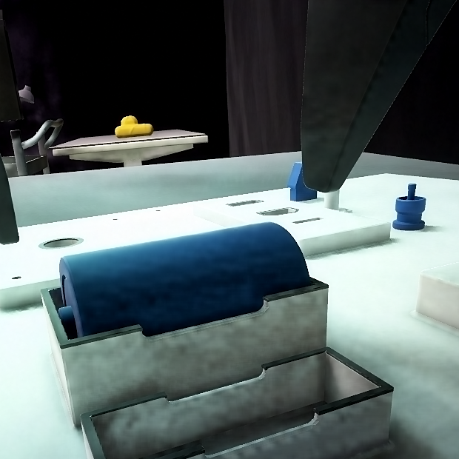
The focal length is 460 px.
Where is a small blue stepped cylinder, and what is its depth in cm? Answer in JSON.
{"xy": [407, 212], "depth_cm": 22.5}
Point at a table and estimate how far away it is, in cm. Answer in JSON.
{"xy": [166, 138], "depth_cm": 171.0}
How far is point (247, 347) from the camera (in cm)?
11.0
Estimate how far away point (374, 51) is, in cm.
9.9
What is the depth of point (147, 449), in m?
0.089
